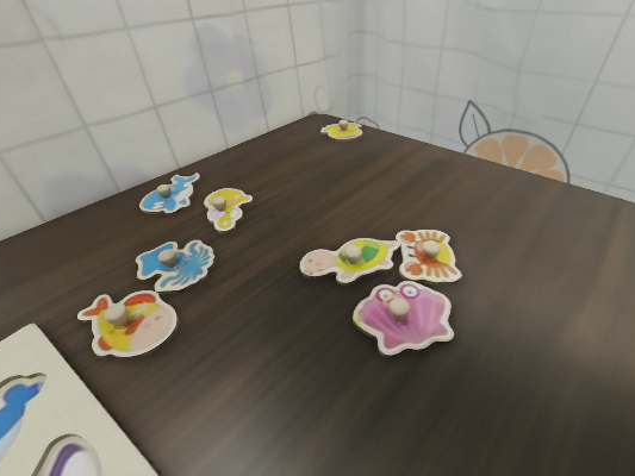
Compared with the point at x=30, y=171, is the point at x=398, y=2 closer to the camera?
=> no
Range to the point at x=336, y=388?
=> 174 mm
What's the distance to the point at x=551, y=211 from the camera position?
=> 283 mm
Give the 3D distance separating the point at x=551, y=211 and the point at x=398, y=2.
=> 448 mm
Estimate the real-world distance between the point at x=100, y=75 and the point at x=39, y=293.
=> 204 mm
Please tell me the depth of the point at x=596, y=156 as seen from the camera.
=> 430 mm
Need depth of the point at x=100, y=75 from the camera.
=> 306 mm
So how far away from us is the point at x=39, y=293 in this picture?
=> 241 mm
